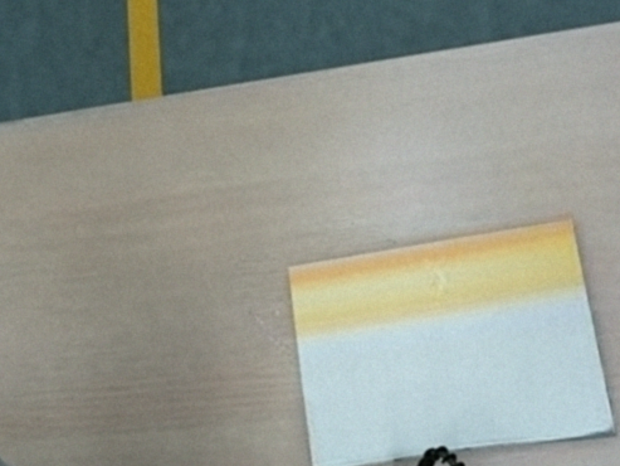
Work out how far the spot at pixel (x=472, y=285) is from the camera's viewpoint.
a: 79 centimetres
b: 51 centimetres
a

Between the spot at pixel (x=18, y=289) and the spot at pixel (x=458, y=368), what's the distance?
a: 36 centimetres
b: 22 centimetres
a

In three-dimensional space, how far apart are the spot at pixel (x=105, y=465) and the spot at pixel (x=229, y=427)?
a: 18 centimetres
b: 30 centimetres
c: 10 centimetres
c

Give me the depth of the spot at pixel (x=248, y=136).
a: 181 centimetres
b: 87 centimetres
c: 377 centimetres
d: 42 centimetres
b

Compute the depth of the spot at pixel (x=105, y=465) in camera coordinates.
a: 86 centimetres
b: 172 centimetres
a

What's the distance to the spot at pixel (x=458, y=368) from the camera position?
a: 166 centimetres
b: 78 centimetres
b

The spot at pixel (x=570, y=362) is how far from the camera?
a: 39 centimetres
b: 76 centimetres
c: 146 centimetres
b

